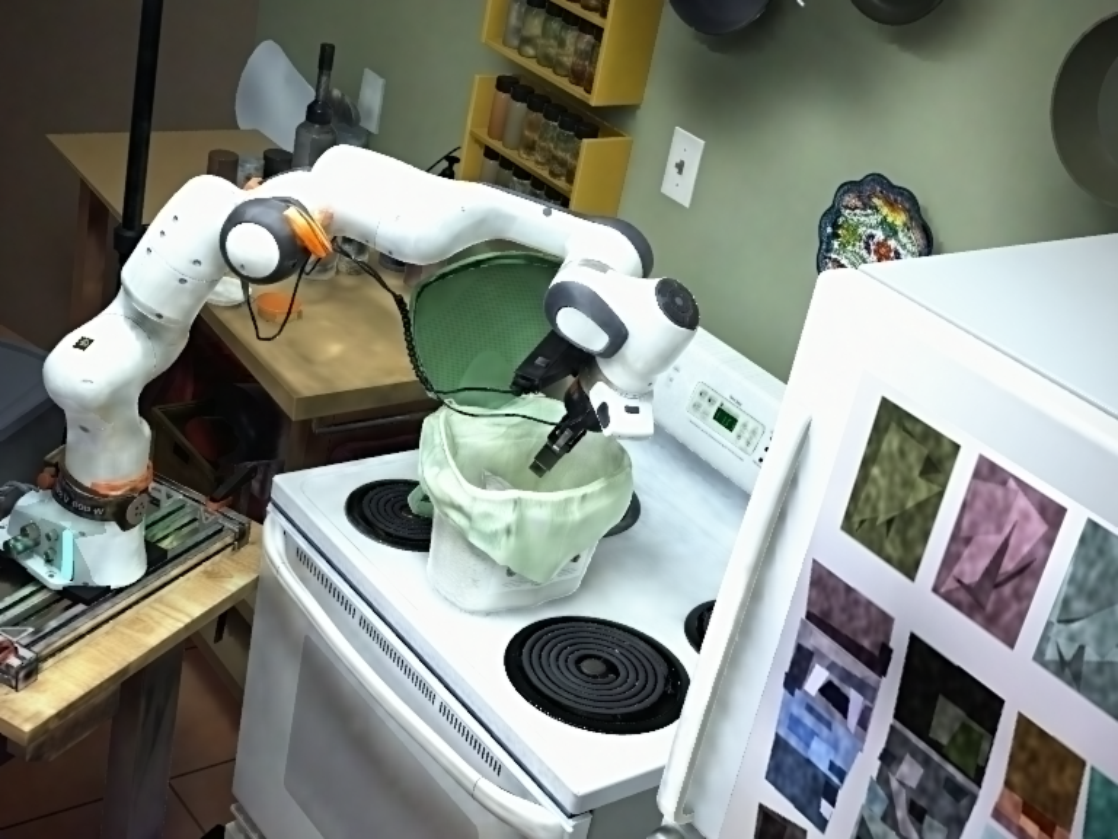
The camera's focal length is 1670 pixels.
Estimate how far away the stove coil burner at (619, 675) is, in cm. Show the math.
True size ≈ 20.6 cm
Endpoints: (525, 643), (676, 695)
Apparent size = √((676 - 525)² + (695 - 643)²) = 160 px
Distance from the camera = focal length × true size / apparent size = 1670 × 20.6 / 160 = 215.0 cm
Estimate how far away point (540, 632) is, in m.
2.199
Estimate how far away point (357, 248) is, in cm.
310.6
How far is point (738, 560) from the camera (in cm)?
146.1
